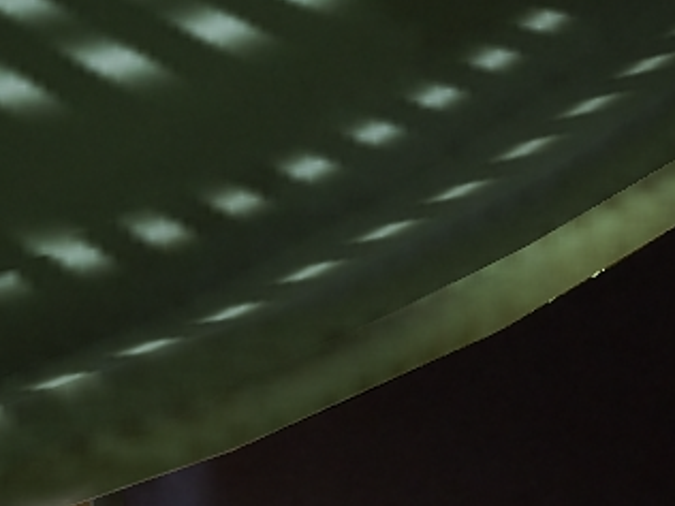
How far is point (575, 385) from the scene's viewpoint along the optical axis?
54.9 cm

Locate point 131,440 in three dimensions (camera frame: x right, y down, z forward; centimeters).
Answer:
(-1.3, 1.2, 41.0)

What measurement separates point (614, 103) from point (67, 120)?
40 mm

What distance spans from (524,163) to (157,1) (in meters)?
0.040

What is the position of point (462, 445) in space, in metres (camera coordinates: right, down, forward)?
(0.011, 0.016, 0.551)

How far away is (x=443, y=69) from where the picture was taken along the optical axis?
45.1 cm

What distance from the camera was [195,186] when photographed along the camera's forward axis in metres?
0.442

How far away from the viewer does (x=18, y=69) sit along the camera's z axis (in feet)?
1.489

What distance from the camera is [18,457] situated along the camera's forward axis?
0.409 metres

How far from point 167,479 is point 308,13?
0.327 feet

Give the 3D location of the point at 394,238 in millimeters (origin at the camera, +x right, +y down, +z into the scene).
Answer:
(4, -1, 424)

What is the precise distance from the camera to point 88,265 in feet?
1.429

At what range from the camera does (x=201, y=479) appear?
1.804ft

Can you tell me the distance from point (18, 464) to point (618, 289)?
0.141 metres

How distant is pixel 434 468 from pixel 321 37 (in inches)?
4.05

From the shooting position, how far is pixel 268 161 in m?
0.443

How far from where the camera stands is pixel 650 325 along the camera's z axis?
0.546 meters
